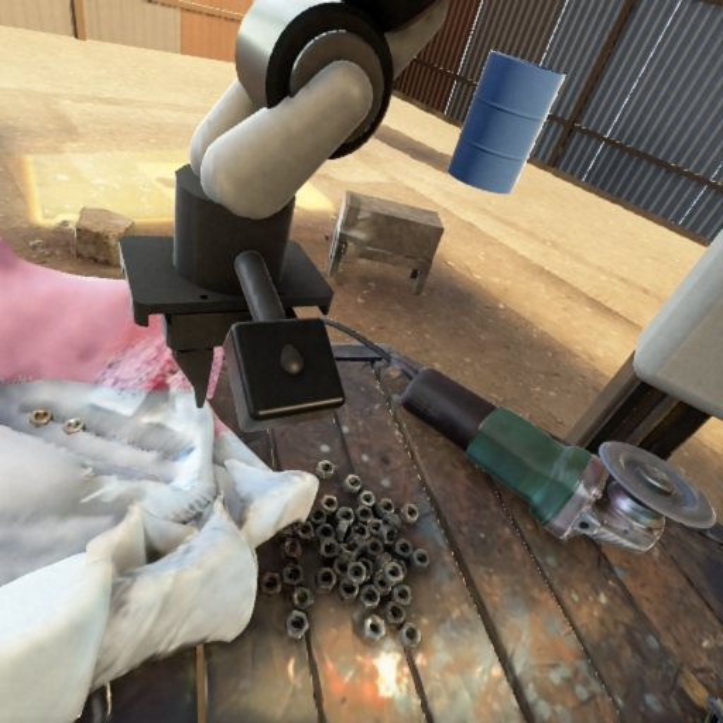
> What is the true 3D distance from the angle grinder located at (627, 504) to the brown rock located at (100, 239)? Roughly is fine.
1.74 m
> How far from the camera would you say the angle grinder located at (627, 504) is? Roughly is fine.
0.34 m
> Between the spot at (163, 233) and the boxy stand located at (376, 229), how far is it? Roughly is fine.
0.89 m
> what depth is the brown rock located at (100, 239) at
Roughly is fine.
1.59 m
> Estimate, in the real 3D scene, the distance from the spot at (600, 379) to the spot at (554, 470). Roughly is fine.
1.70 m
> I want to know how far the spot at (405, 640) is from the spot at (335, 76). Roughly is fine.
0.30 m
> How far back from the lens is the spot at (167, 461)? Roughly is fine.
0.32 m
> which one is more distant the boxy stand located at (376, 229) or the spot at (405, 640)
The boxy stand located at (376, 229)
